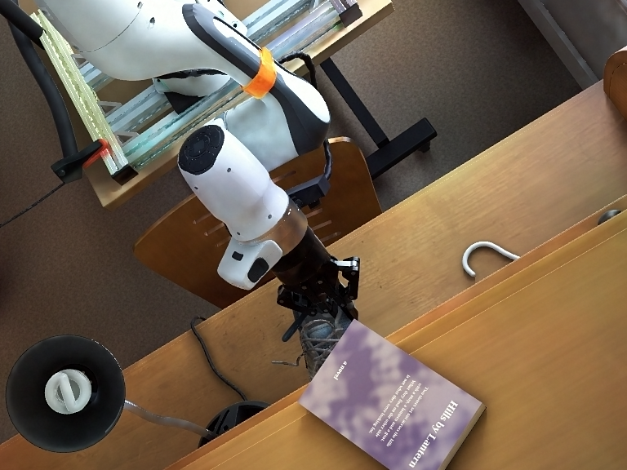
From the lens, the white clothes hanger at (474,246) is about 1.52 m away.
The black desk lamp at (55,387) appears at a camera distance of 1.11 m.
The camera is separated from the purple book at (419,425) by 1.01 m.
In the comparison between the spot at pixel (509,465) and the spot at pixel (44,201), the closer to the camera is the spot at pixel (509,465).
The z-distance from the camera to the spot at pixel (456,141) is 2.39 m.
